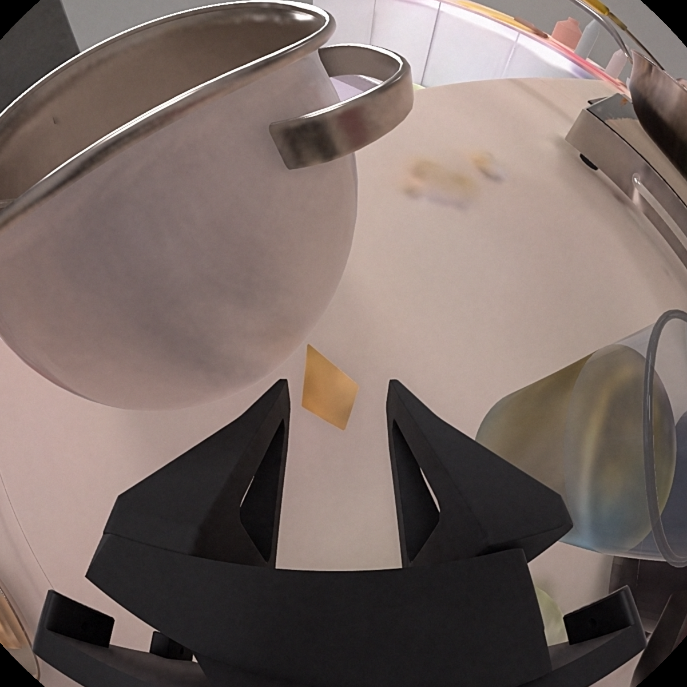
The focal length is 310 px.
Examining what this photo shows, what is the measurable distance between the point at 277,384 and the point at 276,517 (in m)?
0.045

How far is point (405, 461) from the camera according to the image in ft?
0.318

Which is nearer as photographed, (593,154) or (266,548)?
(266,548)

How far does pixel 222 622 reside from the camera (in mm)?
29

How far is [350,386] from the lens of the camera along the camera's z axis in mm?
120

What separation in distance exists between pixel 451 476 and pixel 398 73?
7.3 centimetres

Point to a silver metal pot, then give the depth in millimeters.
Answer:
(199, 280), 43 millimeters

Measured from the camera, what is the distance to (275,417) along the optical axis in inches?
3.52

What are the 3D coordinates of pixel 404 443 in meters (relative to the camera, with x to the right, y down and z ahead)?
(0.021, 0.034, 0.101)

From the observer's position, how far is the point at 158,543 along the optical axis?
0.114ft

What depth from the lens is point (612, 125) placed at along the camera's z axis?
165 mm

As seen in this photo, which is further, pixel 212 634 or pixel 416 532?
pixel 416 532

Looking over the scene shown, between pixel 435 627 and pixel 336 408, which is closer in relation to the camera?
pixel 435 627

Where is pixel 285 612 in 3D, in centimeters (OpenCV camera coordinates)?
(-0.8, 3.6, 3.0)

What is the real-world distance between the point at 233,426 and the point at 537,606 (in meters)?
0.073

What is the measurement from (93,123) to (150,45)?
0.130ft

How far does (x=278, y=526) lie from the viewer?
0.090m

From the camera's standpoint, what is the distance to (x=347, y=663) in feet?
0.081

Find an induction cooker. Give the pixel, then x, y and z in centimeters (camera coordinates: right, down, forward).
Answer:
(639, 171), at (27.2, -15.7, 16.2)
